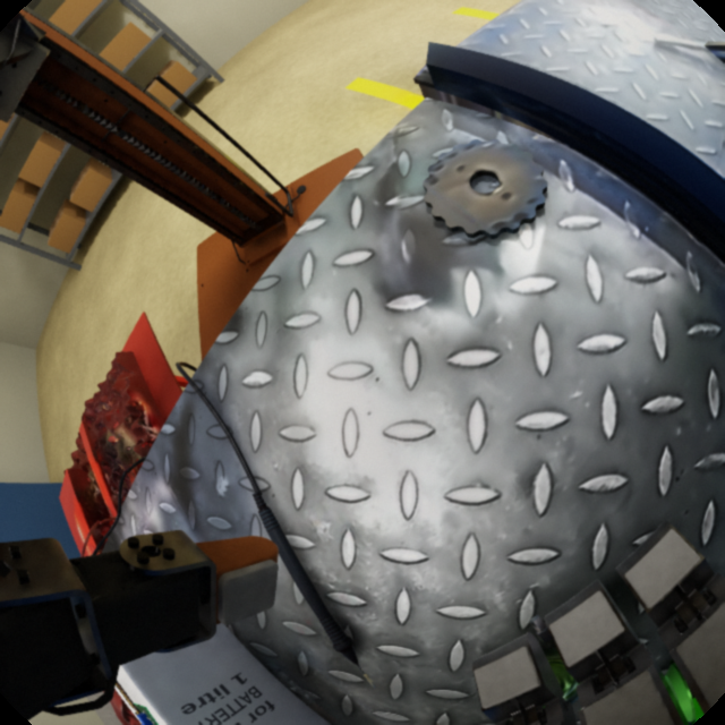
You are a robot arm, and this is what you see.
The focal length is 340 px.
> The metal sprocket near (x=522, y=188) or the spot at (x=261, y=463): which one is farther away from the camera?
The spot at (x=261, y=463).
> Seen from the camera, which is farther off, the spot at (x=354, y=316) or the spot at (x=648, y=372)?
The spot at (x=354, y=316).
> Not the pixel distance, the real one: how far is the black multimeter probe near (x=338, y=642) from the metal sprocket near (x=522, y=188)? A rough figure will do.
28 cm.
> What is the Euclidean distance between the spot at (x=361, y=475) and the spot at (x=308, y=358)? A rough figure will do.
7 cm.
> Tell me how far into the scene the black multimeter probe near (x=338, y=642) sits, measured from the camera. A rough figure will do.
15 cm.
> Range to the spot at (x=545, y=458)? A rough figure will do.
14 cm.
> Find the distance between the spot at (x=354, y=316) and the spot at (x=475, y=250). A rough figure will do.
8 cm.
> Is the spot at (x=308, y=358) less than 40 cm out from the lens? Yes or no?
Yes.
